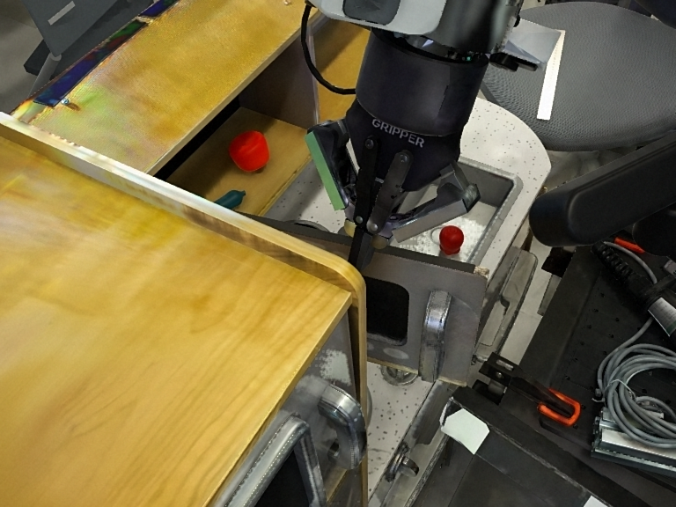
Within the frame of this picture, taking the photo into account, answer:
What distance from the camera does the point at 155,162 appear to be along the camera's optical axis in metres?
0.59

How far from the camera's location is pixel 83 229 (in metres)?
0.52

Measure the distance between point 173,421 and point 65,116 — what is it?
14.02 inches

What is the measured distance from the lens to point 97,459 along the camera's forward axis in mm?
404

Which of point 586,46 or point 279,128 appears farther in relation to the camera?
point 586,46

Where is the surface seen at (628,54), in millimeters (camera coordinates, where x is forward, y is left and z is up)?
(1496, -637, 436)

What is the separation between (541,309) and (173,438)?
0.73 metres

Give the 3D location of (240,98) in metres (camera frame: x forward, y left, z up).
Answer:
(0.904, 0.129, 0.206)

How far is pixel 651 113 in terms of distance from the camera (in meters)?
1.38

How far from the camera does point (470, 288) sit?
1.741 feet

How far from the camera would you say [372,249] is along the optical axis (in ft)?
1.64

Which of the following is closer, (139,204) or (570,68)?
(139,204)

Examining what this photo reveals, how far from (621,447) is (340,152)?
1.357 feet

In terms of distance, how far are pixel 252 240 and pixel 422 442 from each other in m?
0.66

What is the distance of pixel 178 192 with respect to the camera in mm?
515

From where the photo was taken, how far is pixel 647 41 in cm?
152.2

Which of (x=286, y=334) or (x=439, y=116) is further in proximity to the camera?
(x=286, y=334)
